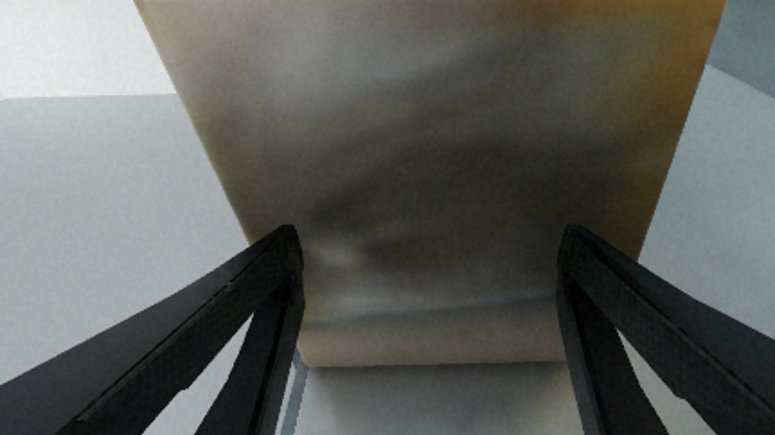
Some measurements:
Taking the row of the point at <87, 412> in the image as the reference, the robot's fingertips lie above it.
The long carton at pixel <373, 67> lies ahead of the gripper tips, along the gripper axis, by 11mm.
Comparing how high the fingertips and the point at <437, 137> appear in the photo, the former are lower.
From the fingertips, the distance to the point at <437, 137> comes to 28mm.
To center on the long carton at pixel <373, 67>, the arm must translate left.
